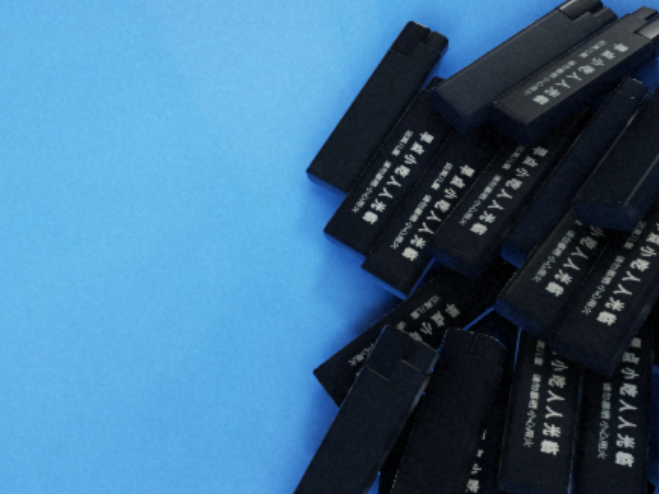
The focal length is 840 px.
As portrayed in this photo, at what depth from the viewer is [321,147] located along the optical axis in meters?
0.333

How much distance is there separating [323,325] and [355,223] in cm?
4.0

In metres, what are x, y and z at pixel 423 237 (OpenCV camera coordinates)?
(0.033, -0.004, 0.316)

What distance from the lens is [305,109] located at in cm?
35.3

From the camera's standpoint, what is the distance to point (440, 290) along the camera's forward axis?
309mm

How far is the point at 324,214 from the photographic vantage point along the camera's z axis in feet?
1.106

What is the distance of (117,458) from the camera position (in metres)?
0.316

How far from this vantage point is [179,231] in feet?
1.123

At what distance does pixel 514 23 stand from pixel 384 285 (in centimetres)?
12.5

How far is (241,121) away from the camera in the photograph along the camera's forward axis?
0.355 metres

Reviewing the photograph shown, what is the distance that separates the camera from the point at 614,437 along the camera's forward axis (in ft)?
0.914

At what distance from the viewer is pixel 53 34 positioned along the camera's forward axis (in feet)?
1.255

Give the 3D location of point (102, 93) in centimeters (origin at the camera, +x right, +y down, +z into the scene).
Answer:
(-10.3, -6.9, 36.8)

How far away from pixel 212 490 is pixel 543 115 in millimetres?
178

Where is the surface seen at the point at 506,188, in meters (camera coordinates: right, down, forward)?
(0.062, -0.021, 0.310)

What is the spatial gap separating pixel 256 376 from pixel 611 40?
0.598ft

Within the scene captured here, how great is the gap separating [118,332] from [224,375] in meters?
0.047
